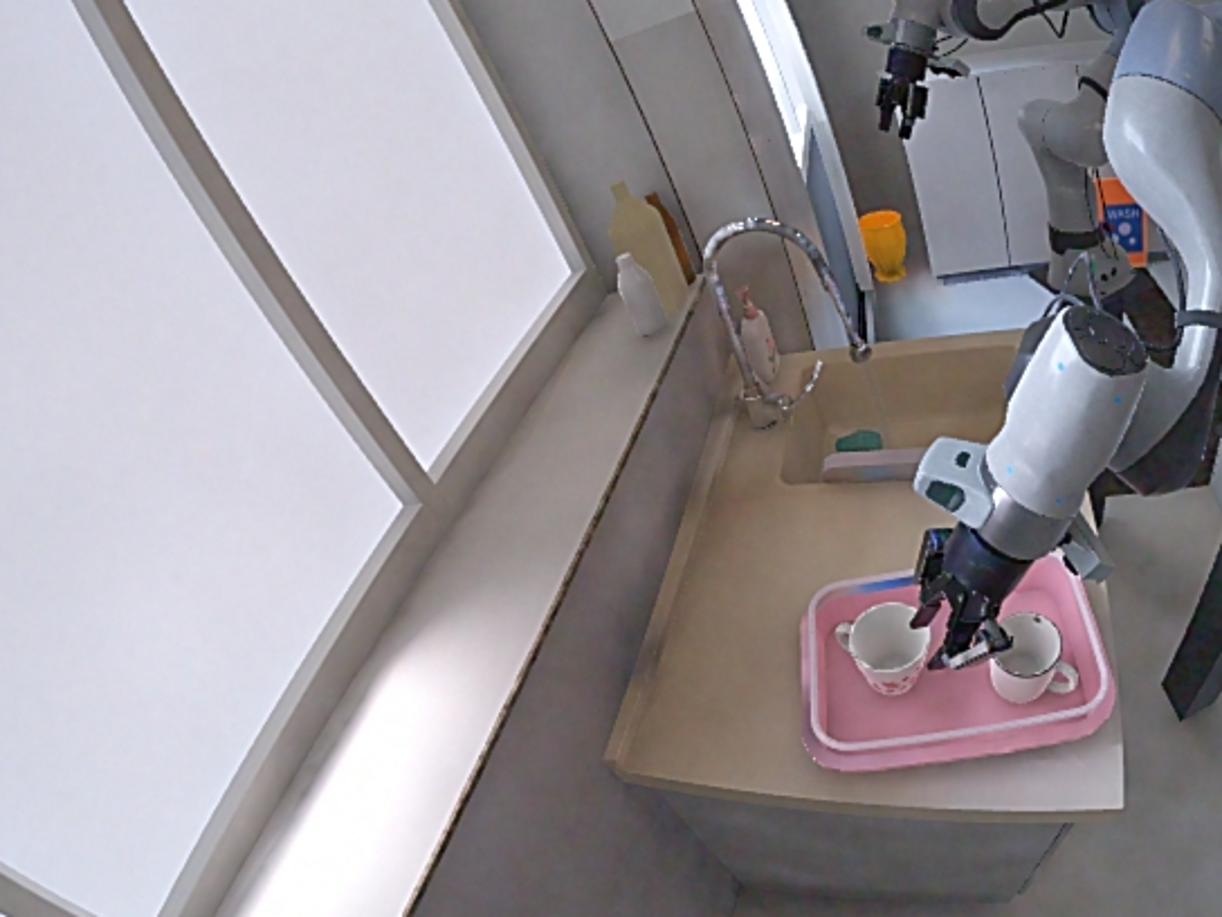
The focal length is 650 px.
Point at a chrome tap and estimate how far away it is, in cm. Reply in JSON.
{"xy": [776, 410], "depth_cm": 106.7}
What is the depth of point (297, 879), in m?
0.520
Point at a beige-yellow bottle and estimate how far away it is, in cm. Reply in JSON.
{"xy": [663, 268], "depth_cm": 110.7}
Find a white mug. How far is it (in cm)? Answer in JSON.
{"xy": [872, 648], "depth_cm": 67.8}
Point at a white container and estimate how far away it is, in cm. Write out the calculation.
Position in the image: (632, 282)
Opposite edges: (622, 254), (655, 332)
Size in the image = √((655 − 622)² + (332 − 254)²) = 85 px
Real size ≈ 15.0 cm
Distance from the camera = focal length × real size ÷ size in the image = 650 × 15.0 ÷ 85 = 114.7 cm
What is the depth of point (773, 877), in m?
1.062
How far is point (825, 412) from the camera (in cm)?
124.4
